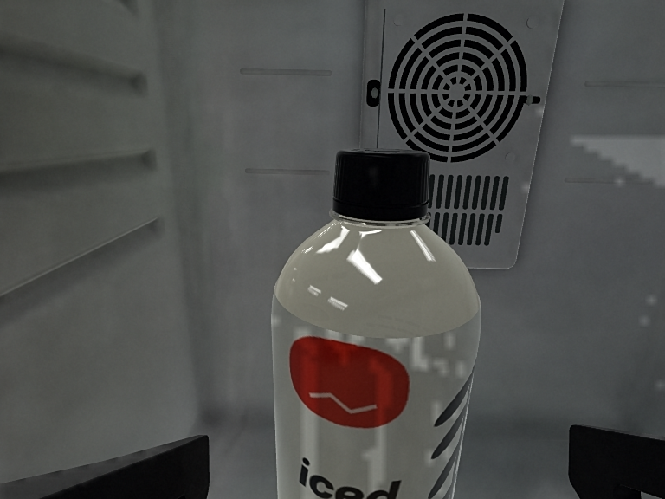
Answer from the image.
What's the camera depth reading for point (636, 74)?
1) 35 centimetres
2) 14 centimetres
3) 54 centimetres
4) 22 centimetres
4)
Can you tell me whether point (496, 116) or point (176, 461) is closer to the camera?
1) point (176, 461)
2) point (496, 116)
1)
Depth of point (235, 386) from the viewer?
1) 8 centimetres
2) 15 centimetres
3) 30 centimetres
3)
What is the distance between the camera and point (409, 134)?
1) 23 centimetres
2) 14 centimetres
1)
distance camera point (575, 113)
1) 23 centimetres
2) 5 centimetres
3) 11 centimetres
1)
